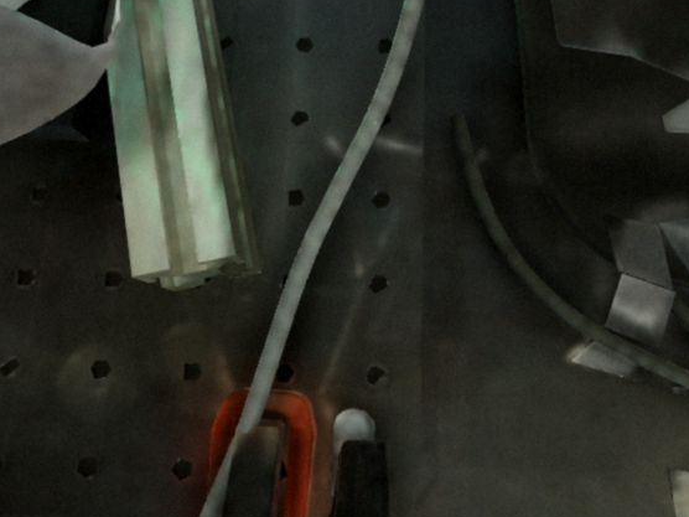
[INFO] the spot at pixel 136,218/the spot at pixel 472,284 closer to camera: The spot at pixel 136,218
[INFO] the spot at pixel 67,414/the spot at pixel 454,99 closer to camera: The spot at pixel 67,414
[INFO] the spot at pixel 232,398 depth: 13.0 cm
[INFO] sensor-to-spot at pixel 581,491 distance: 13.9 cm
